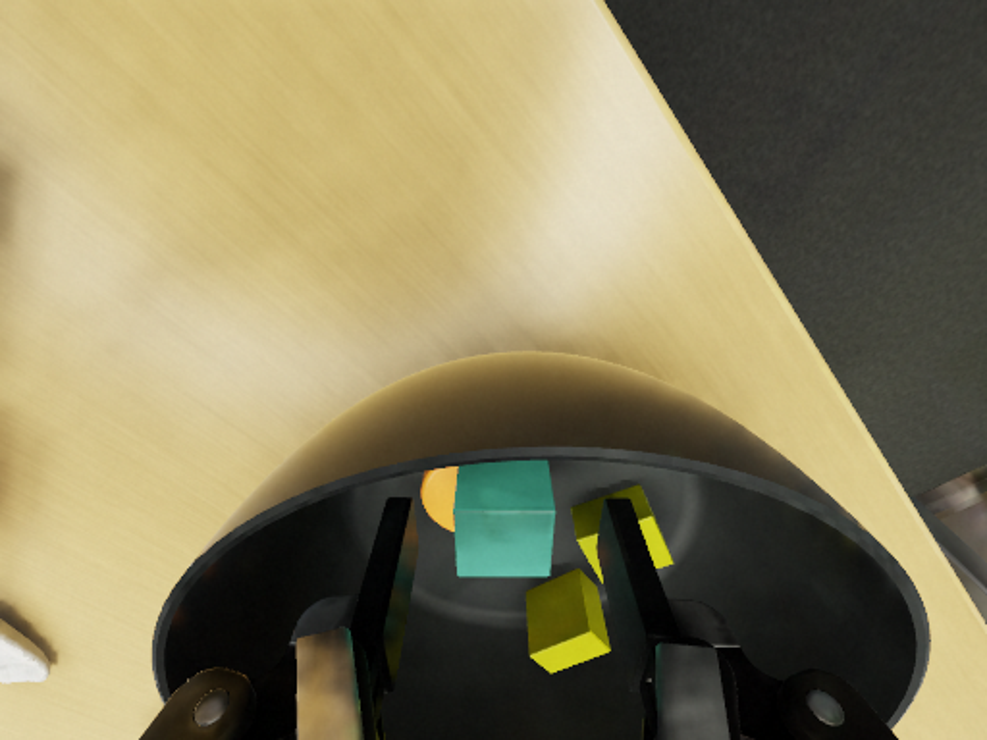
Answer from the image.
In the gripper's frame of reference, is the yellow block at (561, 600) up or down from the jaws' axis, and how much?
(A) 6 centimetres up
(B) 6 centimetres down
(B) 6 centimetres down
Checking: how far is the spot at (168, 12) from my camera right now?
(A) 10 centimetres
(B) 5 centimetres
(A) 10 centimetres
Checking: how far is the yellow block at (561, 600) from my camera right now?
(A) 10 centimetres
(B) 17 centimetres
(B) 17 centimetres
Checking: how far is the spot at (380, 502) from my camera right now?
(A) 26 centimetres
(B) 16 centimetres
(B) 16 centimetres
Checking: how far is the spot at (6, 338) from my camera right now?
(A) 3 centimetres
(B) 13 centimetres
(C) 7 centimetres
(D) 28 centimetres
(B) 13 centimetres
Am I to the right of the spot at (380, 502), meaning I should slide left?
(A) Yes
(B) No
(A) Yes
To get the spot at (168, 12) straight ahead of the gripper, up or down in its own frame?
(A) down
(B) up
(B) up
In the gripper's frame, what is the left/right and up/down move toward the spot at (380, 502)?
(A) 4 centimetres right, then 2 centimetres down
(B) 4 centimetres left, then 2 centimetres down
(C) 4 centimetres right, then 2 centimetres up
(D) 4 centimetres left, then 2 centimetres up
(B) 4 centimetres left, then 2 centimetres down
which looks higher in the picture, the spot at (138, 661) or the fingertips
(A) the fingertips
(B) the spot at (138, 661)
(A) the fingertips
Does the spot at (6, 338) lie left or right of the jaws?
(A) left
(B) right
(A) left
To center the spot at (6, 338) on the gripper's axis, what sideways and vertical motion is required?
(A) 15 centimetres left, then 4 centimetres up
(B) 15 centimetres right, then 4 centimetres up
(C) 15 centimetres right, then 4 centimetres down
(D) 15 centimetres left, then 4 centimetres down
(A) 15 centimetres left, then 4 centimetres up
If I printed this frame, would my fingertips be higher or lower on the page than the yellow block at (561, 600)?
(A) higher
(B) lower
(A) higher
